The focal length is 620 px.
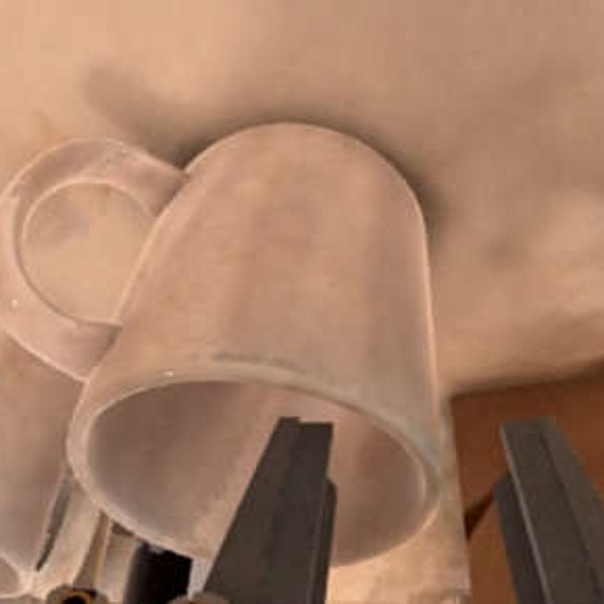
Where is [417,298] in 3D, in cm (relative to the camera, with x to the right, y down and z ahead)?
(2.6, -0.1, 13.7)

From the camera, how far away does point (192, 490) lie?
15.9cm

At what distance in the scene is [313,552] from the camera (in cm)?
9.5

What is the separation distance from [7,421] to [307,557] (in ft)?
0.43

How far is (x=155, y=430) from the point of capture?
16.0 centimetres

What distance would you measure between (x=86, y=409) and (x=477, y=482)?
146 millimetres

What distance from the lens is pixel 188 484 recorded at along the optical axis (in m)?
0.16

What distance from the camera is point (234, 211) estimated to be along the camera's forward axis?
0.432 feet

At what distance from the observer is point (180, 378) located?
0.326 ft

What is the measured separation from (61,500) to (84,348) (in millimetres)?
170

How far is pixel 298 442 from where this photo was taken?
0.13m

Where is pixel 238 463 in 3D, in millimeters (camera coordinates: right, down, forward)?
(-19, 45, 171)

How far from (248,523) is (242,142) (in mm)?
98

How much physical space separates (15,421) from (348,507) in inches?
4.45

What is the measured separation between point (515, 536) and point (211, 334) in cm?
7.3

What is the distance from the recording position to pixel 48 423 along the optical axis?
0.20m

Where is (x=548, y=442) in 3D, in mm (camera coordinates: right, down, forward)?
(51, 29, 118)

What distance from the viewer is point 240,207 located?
0.13 meters
